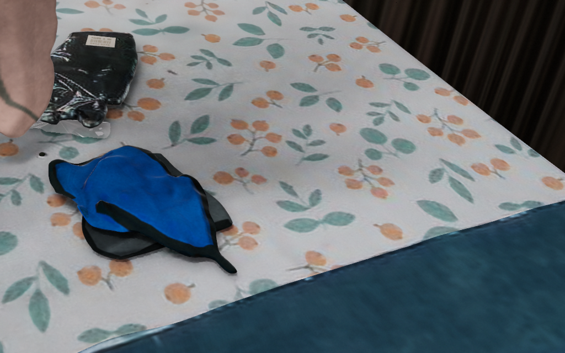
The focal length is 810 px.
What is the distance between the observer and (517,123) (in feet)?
5.047

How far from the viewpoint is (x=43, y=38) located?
0.782 metres

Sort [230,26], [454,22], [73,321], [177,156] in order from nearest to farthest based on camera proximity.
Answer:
[73,321] < [177,156] < [230,26] < [454,22]

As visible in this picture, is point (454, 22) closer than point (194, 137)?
No

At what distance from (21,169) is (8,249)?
0.396 ft

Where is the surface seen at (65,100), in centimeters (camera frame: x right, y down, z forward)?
(-24.9, -8.7, 92.3)

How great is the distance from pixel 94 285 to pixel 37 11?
0.264 m

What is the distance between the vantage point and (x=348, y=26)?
1.213 metres

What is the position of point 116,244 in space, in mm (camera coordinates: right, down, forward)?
(-157, 64, 763)

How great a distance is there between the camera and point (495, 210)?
89.6 cm

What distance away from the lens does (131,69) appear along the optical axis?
1.000 meters

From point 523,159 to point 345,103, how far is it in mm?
231

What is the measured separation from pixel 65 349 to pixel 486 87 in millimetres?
1092

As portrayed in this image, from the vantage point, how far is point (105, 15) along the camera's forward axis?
113.2 centimetres

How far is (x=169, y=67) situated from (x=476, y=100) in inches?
29.11

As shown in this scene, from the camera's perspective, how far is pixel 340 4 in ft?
4.171

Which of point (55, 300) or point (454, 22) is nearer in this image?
point (55, 300)

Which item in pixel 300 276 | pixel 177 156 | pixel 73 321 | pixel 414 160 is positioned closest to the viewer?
pixel 73 321

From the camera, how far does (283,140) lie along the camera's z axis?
94.6 cm

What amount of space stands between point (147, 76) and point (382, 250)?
394 millimetres

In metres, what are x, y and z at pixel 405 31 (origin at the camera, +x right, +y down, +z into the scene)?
(0.242, -0.285, 1.583)

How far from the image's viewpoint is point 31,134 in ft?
2.911

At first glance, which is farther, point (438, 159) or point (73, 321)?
point (438, 159)
